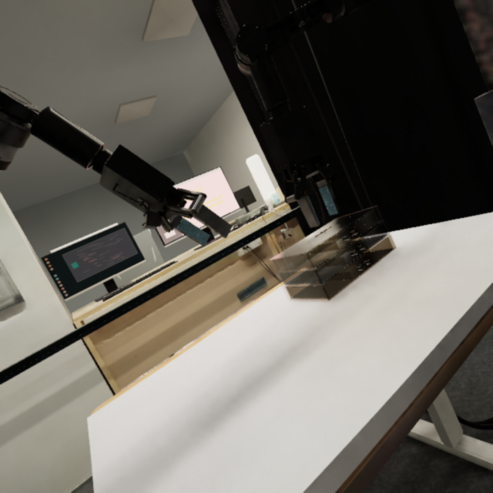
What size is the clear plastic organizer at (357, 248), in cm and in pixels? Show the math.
Physical size ≈ 26.6 cm
Edges: (282, 291), (388, 225)
Size in the image = √((388 - 282)² + (291 - 225)²) = 125 px
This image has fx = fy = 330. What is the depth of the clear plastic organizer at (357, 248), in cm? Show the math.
Depth = focal length · physical size / size in the image = 330 · 26.6 / 125 = 70.2 cm
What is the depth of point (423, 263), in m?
0.578
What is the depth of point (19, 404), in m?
1.382
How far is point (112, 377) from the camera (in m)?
1.579
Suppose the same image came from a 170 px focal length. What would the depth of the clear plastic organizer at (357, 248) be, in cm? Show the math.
Depth = focal length · physical size / size in the image = 170 · 26.6 / 125 = 36.2 cm
